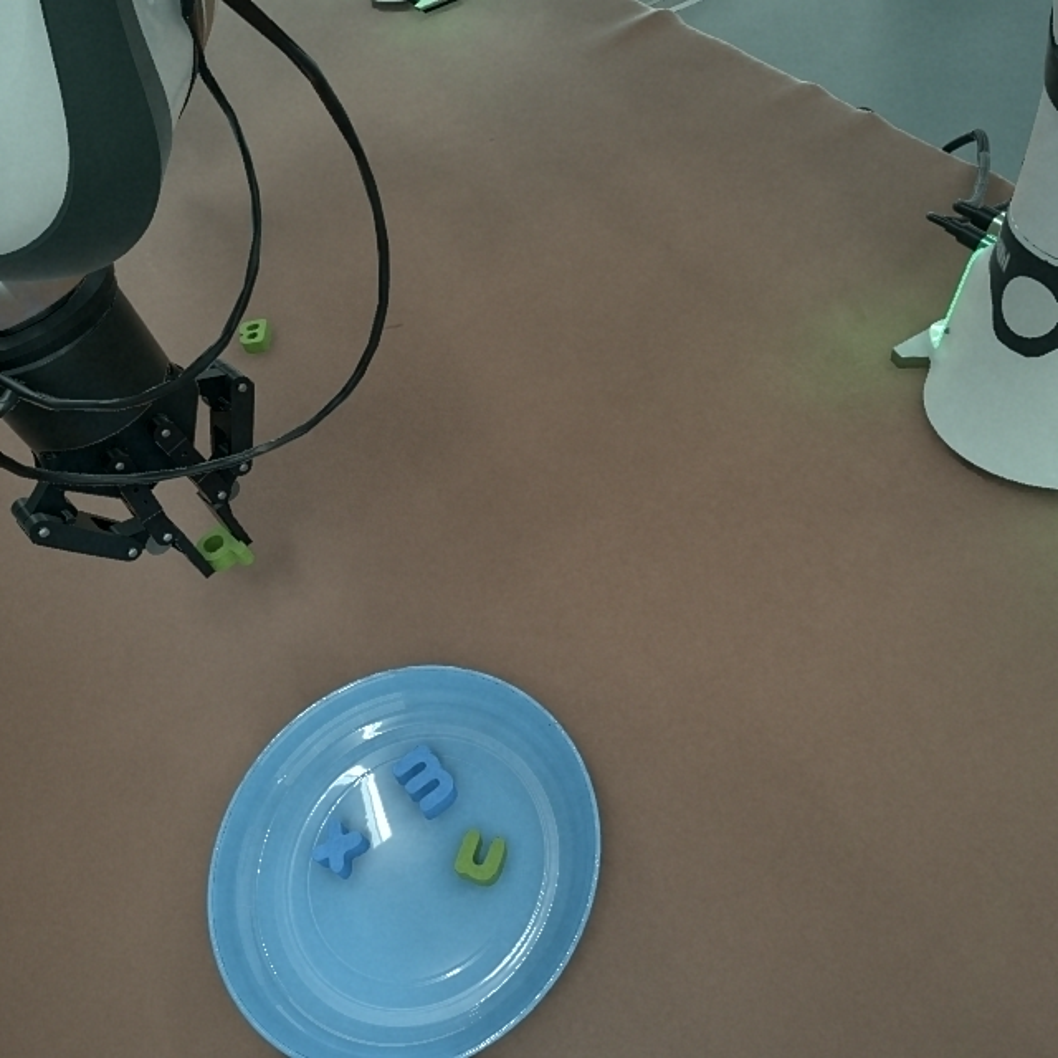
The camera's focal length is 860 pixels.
Question: Is the blue letter at (420, 772) more than 8.7 millimeters wide, edge to edge? Write 1 for yes and 0 for no.
Answer: 1

Question: Length of the blue letter at (420, 772)?
Answer: 37 millimeters

Question: In this picture, how far from the camera is the blue letter at (420, 772)?
Answer: 463 millimeters

